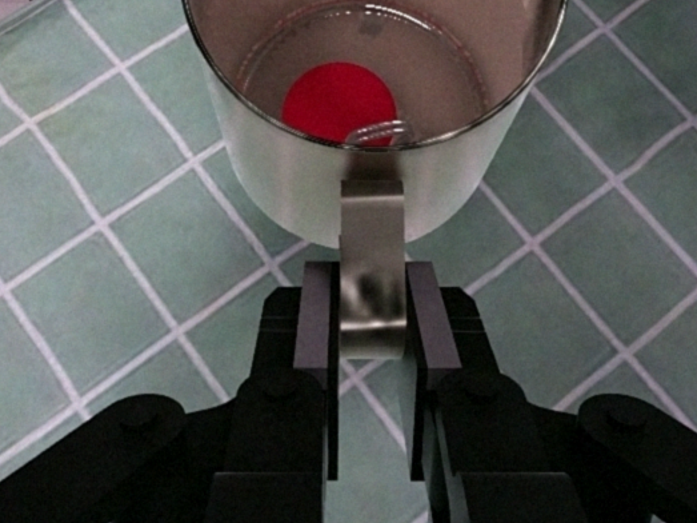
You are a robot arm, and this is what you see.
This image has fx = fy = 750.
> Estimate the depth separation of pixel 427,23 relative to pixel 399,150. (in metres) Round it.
0.09 m
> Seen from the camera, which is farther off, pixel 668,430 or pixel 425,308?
Pixel 425,308
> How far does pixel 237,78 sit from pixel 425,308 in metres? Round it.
0.10 m
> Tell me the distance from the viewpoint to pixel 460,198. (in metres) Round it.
0.17 m
